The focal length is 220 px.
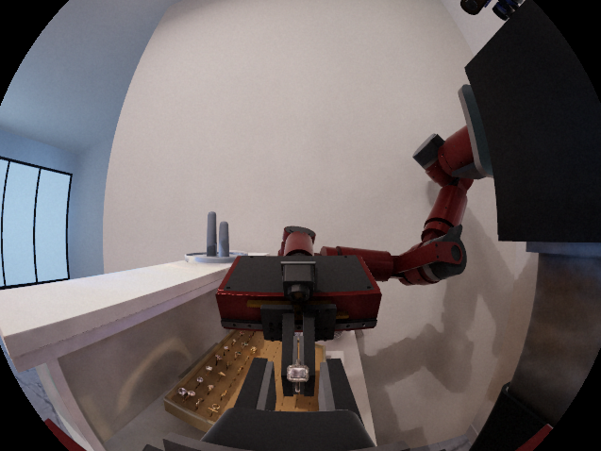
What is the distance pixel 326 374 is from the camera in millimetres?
79

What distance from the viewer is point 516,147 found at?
0.19 meters

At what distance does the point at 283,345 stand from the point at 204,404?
19.6 centimetres

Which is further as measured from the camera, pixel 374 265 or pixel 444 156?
pixel 444 156

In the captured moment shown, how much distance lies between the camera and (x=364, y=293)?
0.602ft

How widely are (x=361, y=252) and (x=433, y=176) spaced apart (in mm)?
323

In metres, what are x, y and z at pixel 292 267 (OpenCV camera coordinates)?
(-0.006, 0.032, 0.170)

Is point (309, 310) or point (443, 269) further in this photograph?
point (443, 269)

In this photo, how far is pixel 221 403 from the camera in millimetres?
215

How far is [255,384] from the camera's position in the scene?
0.232 ft

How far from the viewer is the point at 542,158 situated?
0.487 ft

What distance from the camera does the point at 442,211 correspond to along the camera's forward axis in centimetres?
42.2

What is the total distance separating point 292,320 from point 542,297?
324 mm

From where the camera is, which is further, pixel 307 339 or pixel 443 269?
pixel 443 269

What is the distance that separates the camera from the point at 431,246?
0.33 metres

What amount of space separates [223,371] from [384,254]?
361 mm

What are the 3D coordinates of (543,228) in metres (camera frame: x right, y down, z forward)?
(0.301, 0.004, 0.157)

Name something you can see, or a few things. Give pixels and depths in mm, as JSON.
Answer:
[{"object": "silver ring", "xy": [293, 373], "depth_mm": 101}, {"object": "gray round display stand", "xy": [201, 259], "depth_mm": 411}]
